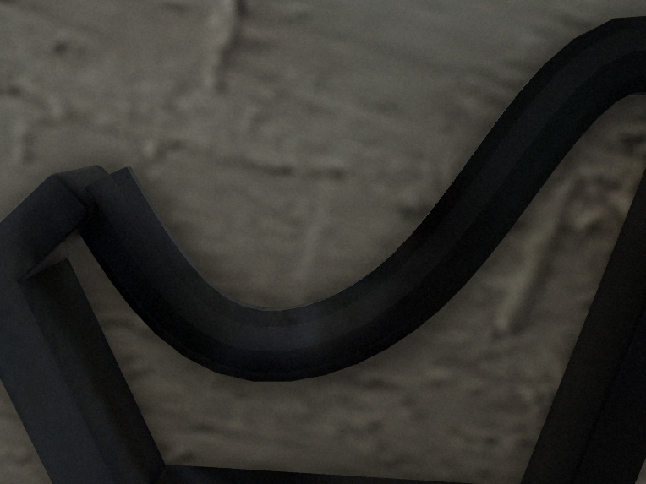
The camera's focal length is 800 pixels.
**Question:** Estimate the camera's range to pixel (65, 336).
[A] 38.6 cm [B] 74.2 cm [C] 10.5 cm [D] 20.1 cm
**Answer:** [C]

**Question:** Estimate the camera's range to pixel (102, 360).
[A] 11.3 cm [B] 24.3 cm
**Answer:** [A]

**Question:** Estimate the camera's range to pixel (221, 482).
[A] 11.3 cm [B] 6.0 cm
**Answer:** [A]

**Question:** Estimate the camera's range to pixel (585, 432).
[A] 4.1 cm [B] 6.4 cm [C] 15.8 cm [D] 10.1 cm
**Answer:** [D]

